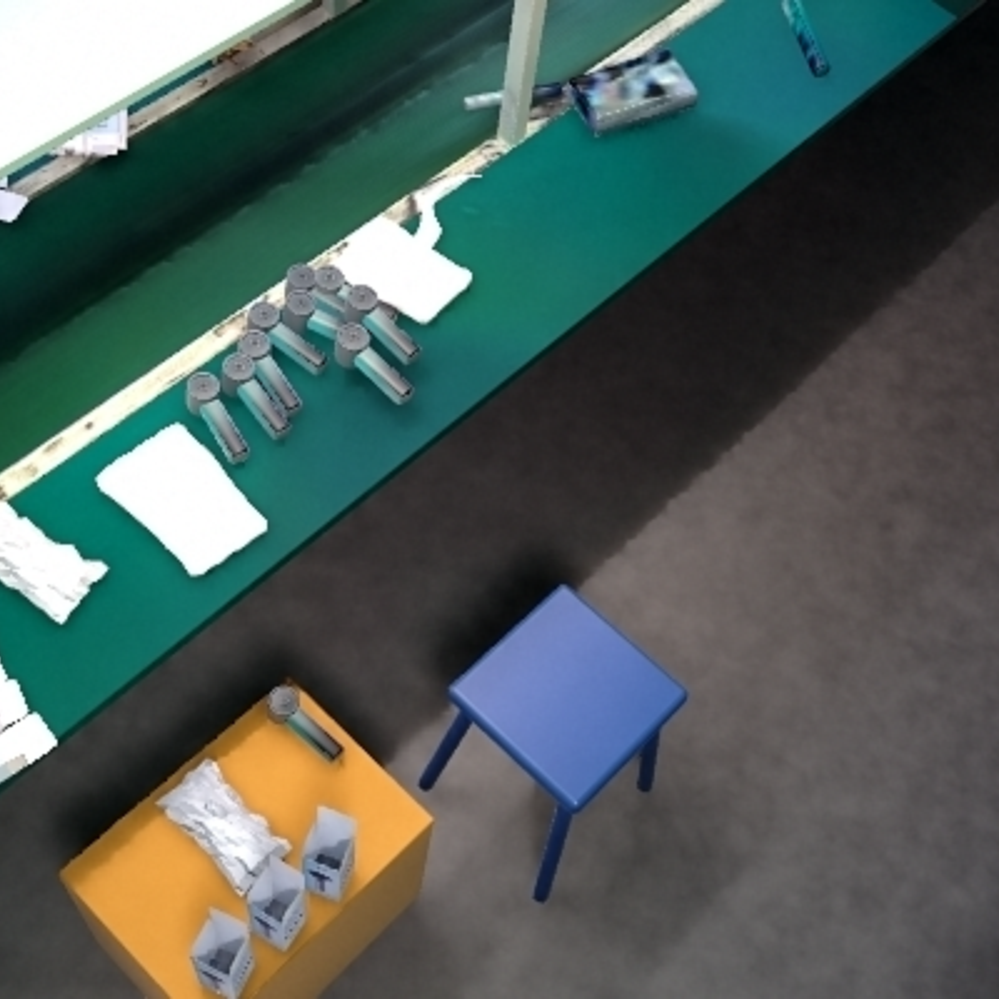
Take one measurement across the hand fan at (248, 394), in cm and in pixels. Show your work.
Actual span ≈ 14.7 cm
Edge pixels: (227, 357), (274, 439)
Span in the image = √((274 − 227)² + (439 − 357)²) = 95 px
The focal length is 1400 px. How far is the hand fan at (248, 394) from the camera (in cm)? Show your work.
Depth = focal length × actual span / span in the image = 1400 × 14.7 / 95 = 216.6 cm
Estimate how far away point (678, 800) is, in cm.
270.7
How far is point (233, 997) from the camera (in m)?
2.015
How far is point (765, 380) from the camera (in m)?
3.259
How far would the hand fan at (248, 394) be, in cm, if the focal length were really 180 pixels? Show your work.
Depth = focal length × actual span / span in the image = 180 × 14.7 / 95 = 27.9 cm
